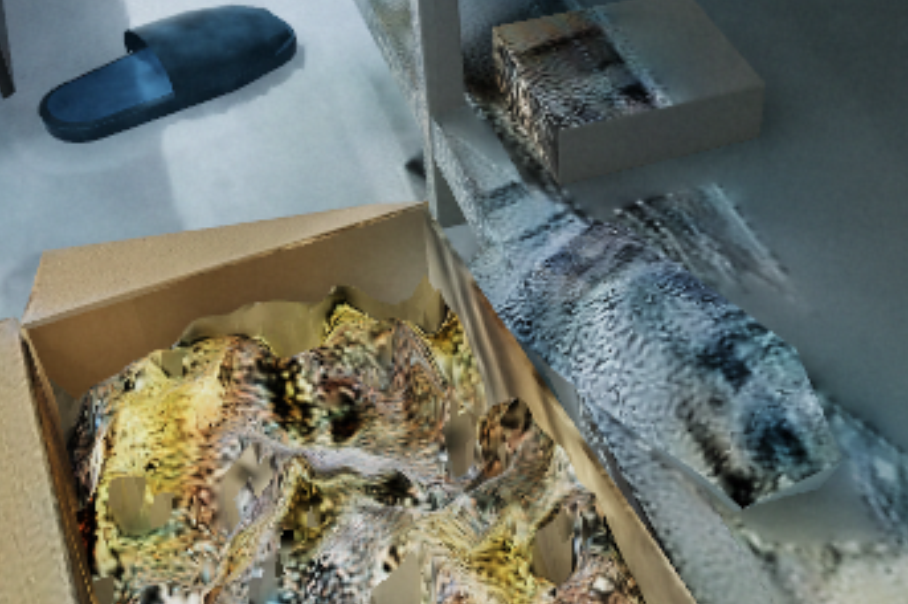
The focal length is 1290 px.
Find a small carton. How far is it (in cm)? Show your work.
Location: (628, 51)
Endpoints: (513, 109), (742, 55)
Size in the image = √((742 − 513)² + (109 − 55)²) = 235 px
Physical size ≈ 17.2 cm
Depth = focal length × physical size ÷ size in the image = 1290 × 17.2 ÷ 235 = 94.4 cm
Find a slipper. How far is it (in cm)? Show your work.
Location: (168, 67)
Endpoints: (37, 112), (285, 23)
Size in the image = √((285 − 37)² + (112 − 23)²) = 263 px
Physical size ≈ 23.7 cm
Depth = focal length × physical size ÷ size in the image = 1290 × 23.7 ÷ 263 = 116.2 cm
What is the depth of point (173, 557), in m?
0.70
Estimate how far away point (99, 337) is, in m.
0.78
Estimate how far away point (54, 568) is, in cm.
63.5
